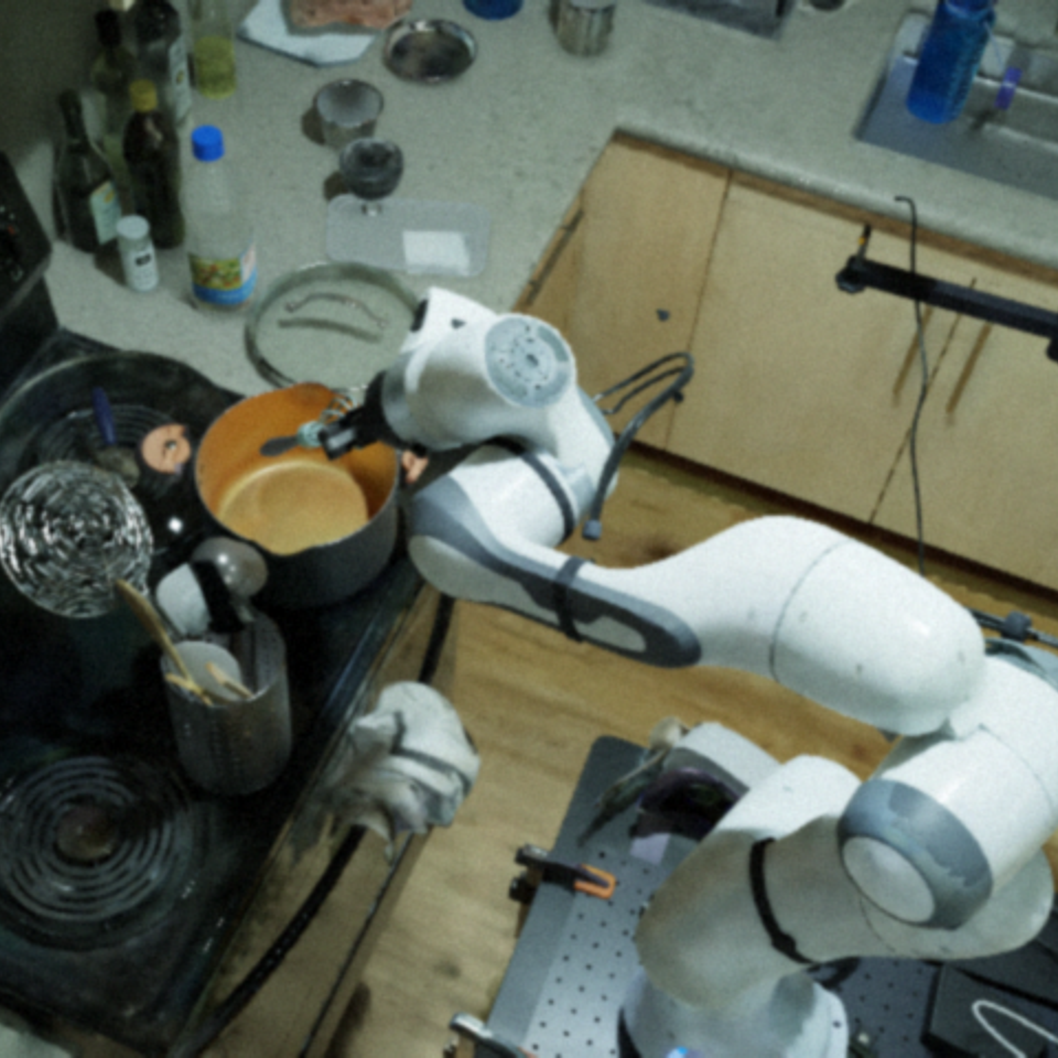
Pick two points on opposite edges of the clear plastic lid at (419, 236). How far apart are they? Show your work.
Actual span: about 22.4 cm
Edges: (326, 228), (486, 242)
Span in pixels = sqrt((486 - 326)^2 + (242 - 228)^2) = 161 px
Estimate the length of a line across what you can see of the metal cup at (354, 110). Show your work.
Actual span: about 9.5 cm
Edges: (322, 122), (383, 101)
Span in pixels = sqrt((383 - 322)^2 + (122 - 101)^2) = 65 px
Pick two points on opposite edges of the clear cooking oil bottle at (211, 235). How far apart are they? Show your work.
Actual span: about 8.7 cm
Edges: (185, 239), (253, 230)
Span in pixels = sqrt((253 - 185)^2 + (239 - 230)^2) = 69 px
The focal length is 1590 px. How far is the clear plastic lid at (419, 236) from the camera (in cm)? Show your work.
Distance = focal length * actual span / span in pixels = 1590 * 22.4 / 161 = 221.2 cm
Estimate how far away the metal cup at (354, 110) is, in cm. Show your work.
Distance = focal length * actual span / span in pixels = 1590 * 9.5 / 65 = 232.4 cm
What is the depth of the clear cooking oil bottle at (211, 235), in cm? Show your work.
Distance = focal length * actual span / span in pixels = 1590 * 8.7 / 69 = 200.5 cm
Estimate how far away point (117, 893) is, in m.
1.586
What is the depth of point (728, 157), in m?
2.321
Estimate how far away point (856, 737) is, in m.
2.746
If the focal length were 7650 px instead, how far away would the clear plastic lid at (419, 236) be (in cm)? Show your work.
Distance = focal length * actual span / span in pixels = 7650 * 22.4 / 161 = 1064.3 cm
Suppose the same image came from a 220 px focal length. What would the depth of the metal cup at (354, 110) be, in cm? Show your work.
Distance = focal length * actual span / span in pixels = 220 * 9.5 / 65 = 32.2 cm
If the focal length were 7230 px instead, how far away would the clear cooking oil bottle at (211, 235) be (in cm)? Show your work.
Distance = focal length * actual span / span in pixels = 7230 * 8.7 / 69 = 911.6 cm
